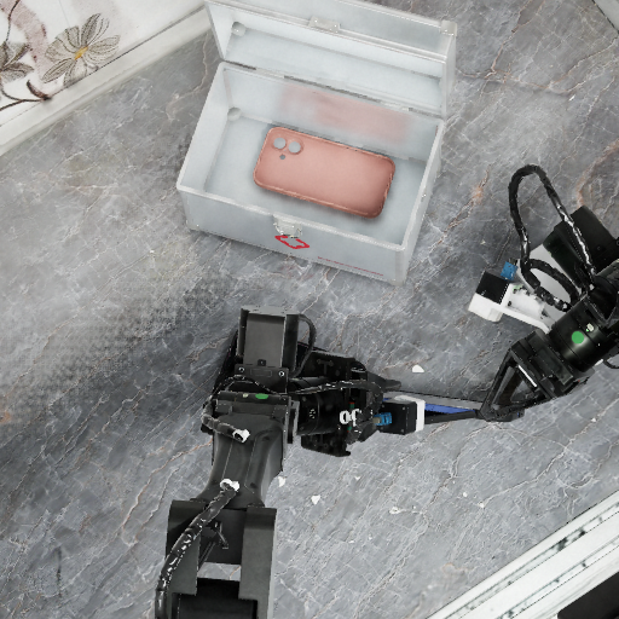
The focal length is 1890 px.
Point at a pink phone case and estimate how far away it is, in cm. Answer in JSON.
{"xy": [357, 179], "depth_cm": 211.7}
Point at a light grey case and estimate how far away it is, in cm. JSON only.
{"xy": [296, 35], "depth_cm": 202.8}
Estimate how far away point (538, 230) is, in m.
2.097
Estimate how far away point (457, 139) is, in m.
2.137
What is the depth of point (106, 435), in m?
2.038
